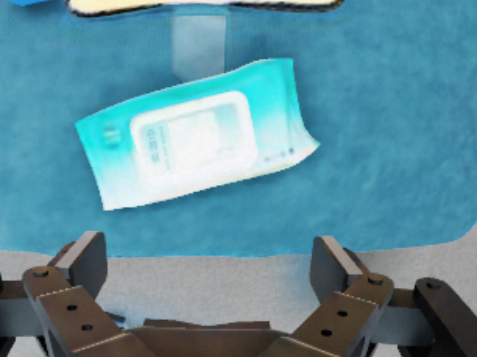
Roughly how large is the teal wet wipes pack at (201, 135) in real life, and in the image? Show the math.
Real span: about 20.5 cm
Edge pixels: (92, 168), (298, 106)
Apparent span = sqrt((298 - 92)^2 + (168 - 106)^2) = 215 px
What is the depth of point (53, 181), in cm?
36.1
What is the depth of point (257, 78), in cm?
30.0
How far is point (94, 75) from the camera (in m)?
0.341
